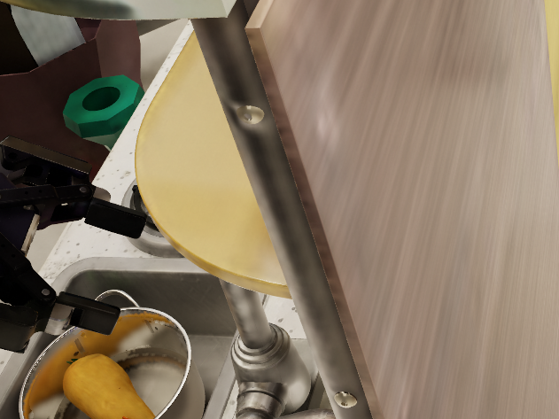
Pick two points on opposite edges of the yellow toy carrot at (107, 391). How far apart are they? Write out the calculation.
True size ≈ 4.2 cm
Endpoints: (85, 414), (126, 373)
Size in the image = √((126 − 85)² + (414 − 373)²) = 58 px
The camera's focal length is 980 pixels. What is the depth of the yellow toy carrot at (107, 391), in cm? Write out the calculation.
Distance from the camera = focal length × true size ÷ size in the image = 980 × 4.2 ÷ 58 = 71.0 cm
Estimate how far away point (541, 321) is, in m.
0.95
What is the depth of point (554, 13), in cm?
113.9
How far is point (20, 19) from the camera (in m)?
1.56
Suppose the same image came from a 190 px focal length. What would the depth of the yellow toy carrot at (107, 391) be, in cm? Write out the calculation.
Distance from the camera = focal length × true size ÷ size in the image = 190 × 4.2 ÷ 58 = 13.8 cm
